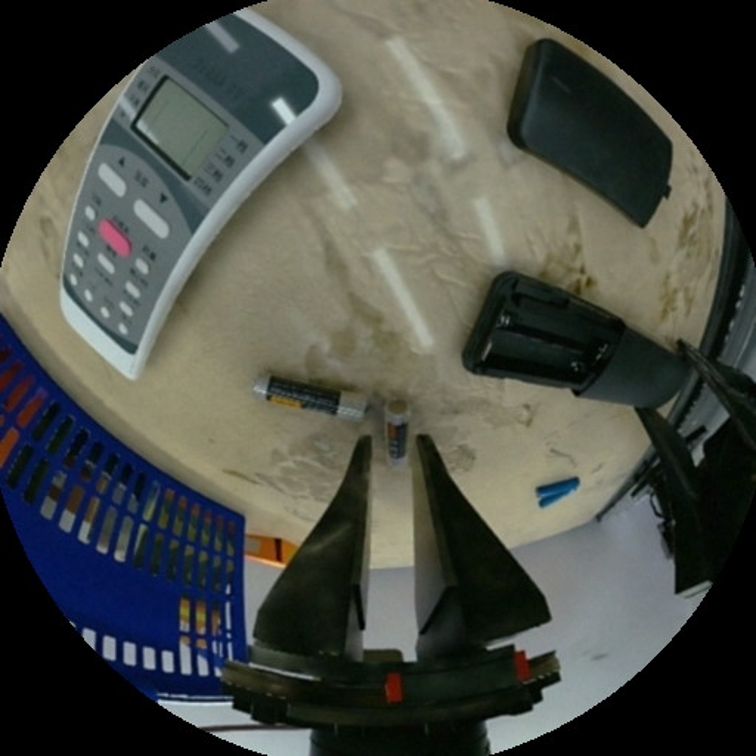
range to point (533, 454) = 15 centimetres.
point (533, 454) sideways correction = Right 9 centimetres.
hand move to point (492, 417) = Right 5 centimetres, up 1 centimetre and forward 2 centimetres.
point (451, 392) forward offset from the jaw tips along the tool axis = 1 centimetre.
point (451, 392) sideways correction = Right 2 centimetres.
